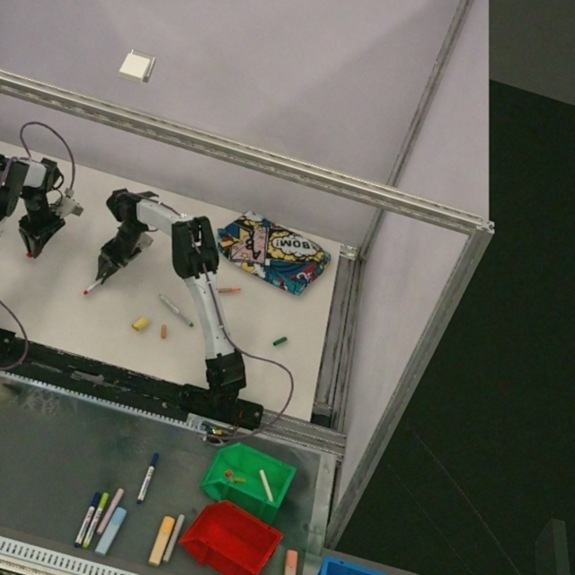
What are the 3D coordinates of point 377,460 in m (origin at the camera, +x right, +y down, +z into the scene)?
(0.184, 0.353, 2.198)

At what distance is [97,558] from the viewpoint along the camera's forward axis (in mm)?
2217

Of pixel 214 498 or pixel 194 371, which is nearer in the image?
pixel 214 498

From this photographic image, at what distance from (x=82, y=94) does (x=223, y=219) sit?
1358mm

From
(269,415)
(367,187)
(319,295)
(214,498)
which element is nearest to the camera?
(367,187)

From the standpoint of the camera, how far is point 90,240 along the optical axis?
290.1 centimetres

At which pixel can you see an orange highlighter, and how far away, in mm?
(156, 553), 2243 mm

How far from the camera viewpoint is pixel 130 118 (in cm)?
174.9

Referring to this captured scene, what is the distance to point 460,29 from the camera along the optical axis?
267.8cm

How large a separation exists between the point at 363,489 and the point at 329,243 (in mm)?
1044

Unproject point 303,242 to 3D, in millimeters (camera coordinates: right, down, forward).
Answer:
(44, -128, 3041)

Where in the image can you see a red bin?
(217, 545)

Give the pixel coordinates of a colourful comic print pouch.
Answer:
[277,257]

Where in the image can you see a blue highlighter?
[105,541]

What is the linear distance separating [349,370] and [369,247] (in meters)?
0.468

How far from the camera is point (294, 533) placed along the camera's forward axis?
2.384 metres

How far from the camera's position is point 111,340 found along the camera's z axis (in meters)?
2.661

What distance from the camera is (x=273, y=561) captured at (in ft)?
7.608

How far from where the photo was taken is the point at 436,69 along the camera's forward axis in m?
2.760

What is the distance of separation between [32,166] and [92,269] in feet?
1.421

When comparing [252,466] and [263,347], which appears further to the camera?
[263,347]
